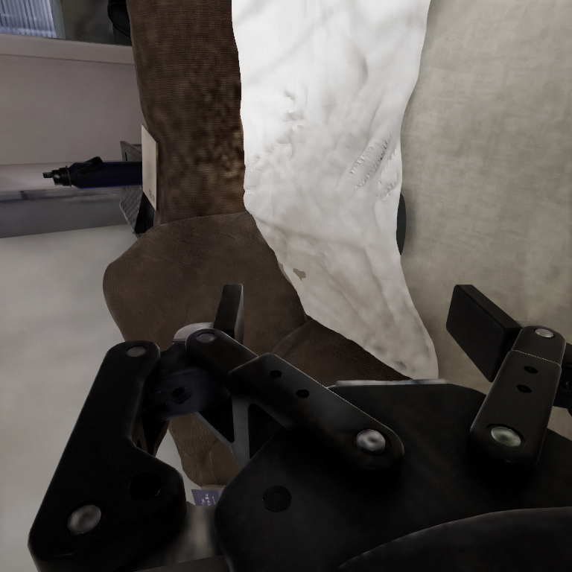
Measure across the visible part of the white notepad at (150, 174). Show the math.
Physical size ≈ 19.1 cm
Edge pixels: (149, 131), (151, 203)
Size in pixels = √((151 - 149)² + (203 - 131)²) = 72 px
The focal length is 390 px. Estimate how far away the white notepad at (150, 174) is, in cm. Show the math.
Distance = focal length · physical size / size in pixels = 390 · 19.1 / 72 = 103.5 cm
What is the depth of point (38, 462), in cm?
74.5
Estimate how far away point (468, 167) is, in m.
0.20
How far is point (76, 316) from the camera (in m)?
1.23
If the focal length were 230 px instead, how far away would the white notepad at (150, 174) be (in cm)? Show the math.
Distance = focal length · physical size / size in pixels = 230 · 19.1 / 72 = 61.0 cm
